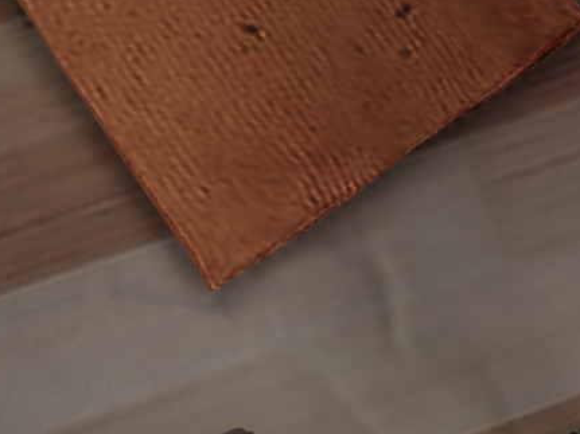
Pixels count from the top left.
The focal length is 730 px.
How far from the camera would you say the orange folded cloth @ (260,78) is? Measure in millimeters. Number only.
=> 153
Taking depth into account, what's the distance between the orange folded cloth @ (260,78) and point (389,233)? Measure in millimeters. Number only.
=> 43
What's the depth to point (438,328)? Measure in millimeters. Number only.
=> 152
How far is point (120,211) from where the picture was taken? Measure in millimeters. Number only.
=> 160
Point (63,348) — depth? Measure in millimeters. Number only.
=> 157
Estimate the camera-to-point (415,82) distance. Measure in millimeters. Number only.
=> 149
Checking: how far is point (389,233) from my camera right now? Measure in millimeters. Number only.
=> 156
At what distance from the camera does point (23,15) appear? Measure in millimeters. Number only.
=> 169
